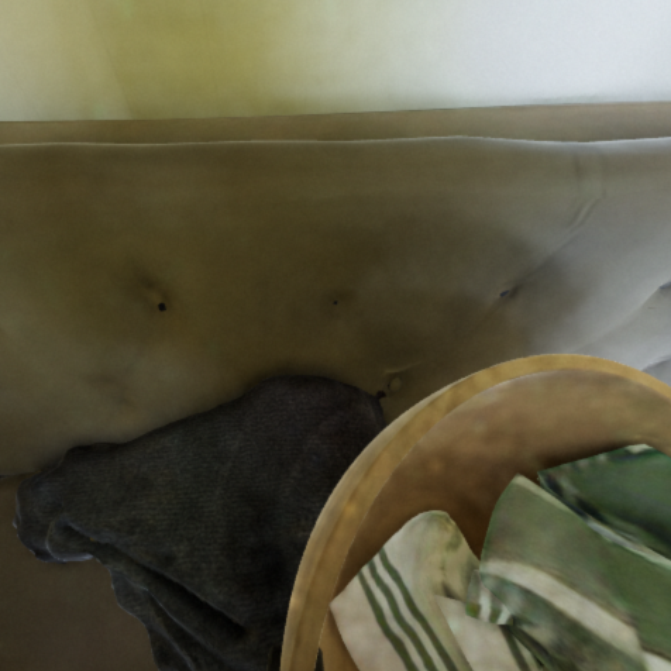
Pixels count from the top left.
Prompt: Report the depth value at the spot at pixel (165, 255). Tell me briefly.
Response: Approximately 246 millimetres.

Prompt: Find the difference in distance from the camera, the spot at pixel (316, 33) versus the spot at pixel (192, 237). Answer in a sentence.
Response: That's about 68 millimetres.

Prompt: How far does the spot at pixel (395, 518) lie from the point of view of this shot? Tell me briefly.
Response: About 221 millimetres.

Prompt: Less than 250 millimetres from the camera: is that where the spot at pixel (567, 137) is?
Response: No

Prompt: What's the distance to the spot at pixel (606, 305) from the camera position? Answer in a sentence.
Response: Its depth is about 354 millimetres.

Prompt: The spot at pixel (598, 642) — depth? Tell me briefly.
Response: About 130 millimetres from the camera.

Prompt: I need the actual distance from the spot at pixel (165, 255) to the spot at pixel (606, 305), not the on-screen one. Tell me briefly.
Response: About 400 millimetres, straight-line.

Prompt: what's the real distance the spot at pixel (316, 33) to the spot at pixel (598, 642)
Tell me briefly.
Response: Looks like 427 millimetres.

